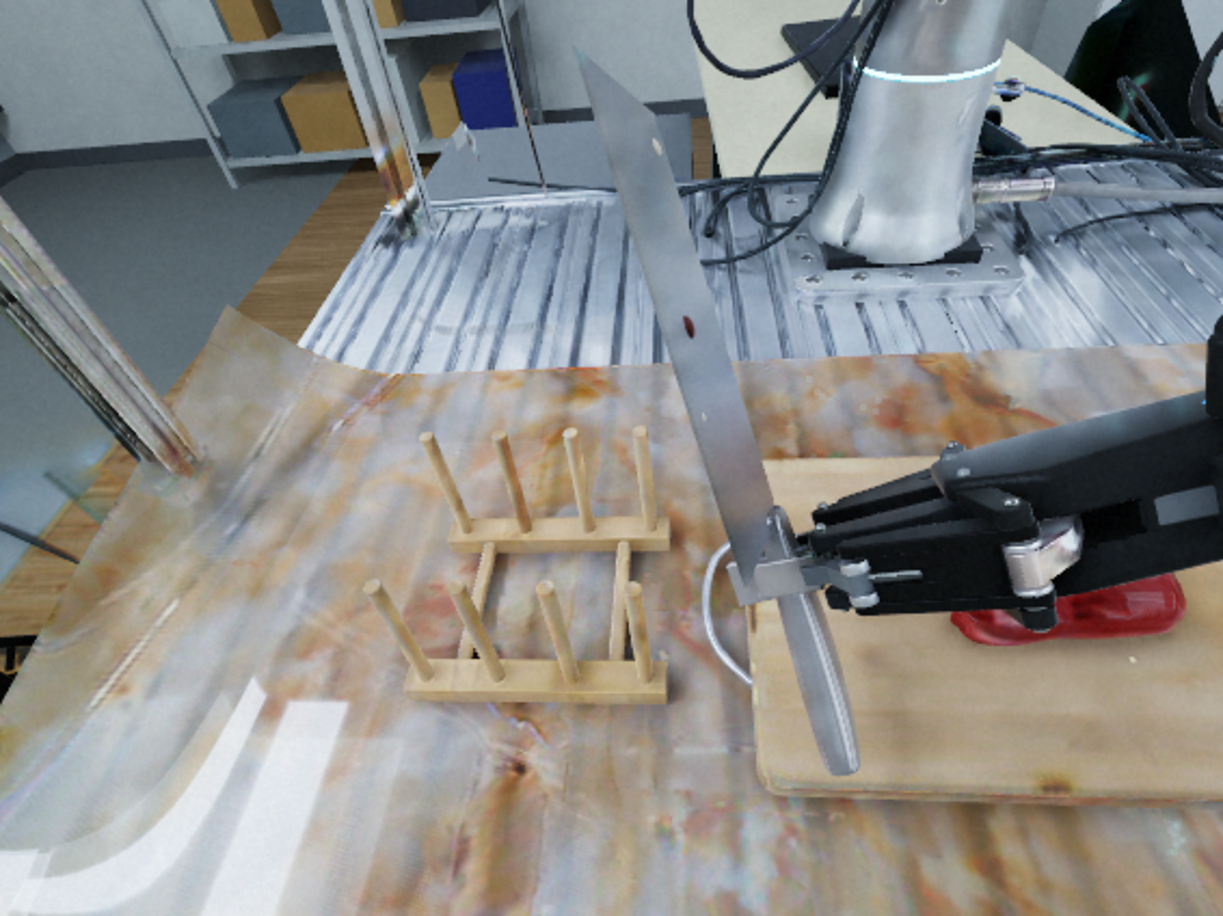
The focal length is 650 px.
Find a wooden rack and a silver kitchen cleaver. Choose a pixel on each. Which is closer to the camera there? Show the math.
Wooden rack: at (511, 677), depth ≈ 38.7 cm
Silver kitchen cleaver: at (632, 139), depth ≈ 23.0 cm
Depths: 23.0 < 38.7
Closer: silver kitchen cleaver
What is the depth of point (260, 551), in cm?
48.2
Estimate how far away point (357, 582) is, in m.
0.47
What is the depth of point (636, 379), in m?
0.59
